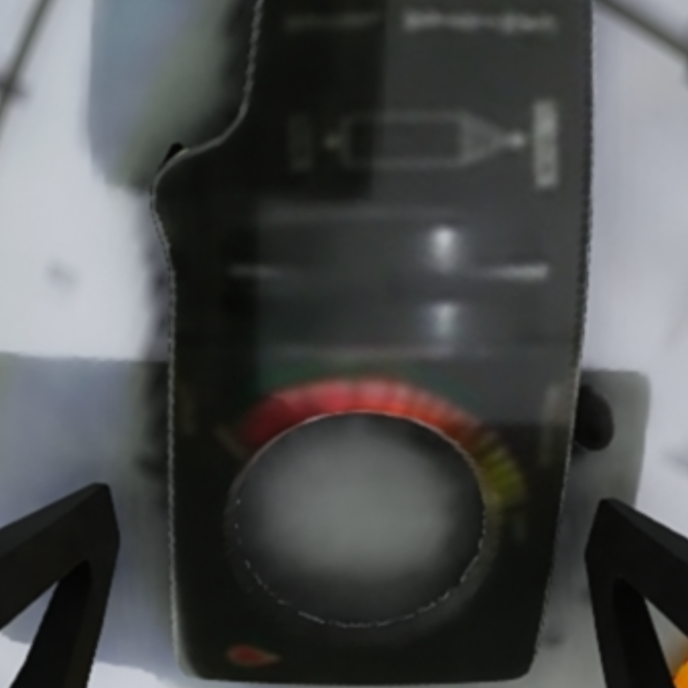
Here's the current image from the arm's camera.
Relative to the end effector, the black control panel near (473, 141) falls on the right.
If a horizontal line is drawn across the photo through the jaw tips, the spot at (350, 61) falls above it.
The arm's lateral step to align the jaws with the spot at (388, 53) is 0.4 cm to the right.
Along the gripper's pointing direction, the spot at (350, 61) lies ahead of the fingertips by 0.8 cm.
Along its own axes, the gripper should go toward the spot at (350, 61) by 0.1 cm to the left and 7.6 cm up.
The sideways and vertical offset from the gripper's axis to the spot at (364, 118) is 0.1 cm to the right and 6.8 cm up.
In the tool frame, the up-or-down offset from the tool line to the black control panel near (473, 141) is 6.5 cm up.
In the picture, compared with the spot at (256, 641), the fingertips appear higher.
